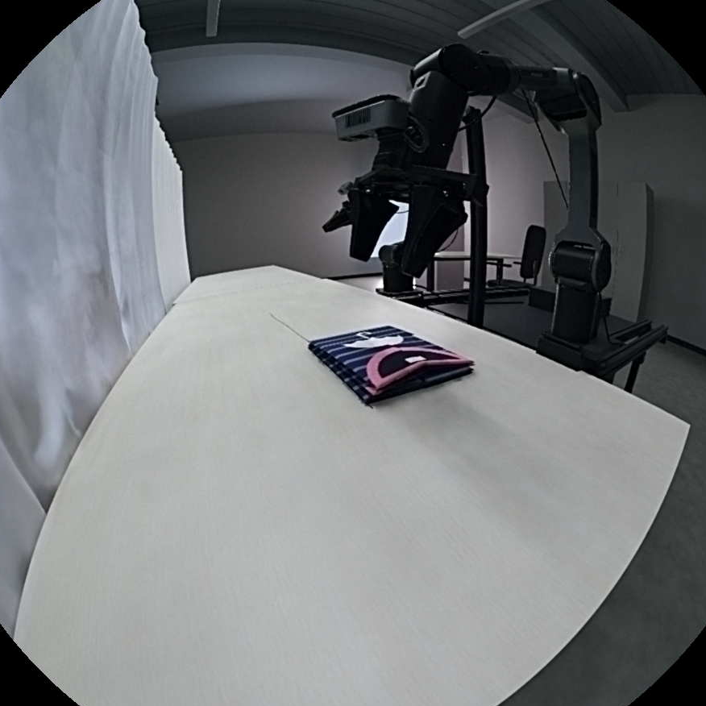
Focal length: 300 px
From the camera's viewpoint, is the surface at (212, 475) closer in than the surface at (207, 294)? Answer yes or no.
yes
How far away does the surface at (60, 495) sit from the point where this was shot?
about 177 millimetres
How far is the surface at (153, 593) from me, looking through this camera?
about 120 millimetres
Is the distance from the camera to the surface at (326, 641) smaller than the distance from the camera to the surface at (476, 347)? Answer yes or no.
yes
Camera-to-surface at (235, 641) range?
about 103 millimetres
